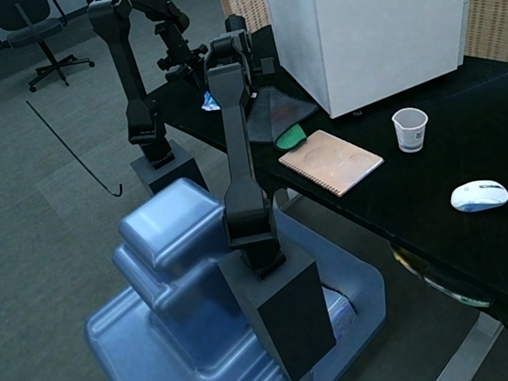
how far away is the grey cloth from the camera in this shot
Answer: 115.9 centimeters.
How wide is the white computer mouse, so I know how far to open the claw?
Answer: 5.5 centimeters.
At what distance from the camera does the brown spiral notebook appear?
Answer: 94.4 centimeters.
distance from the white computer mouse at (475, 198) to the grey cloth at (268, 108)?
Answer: 64.1 centimeters.
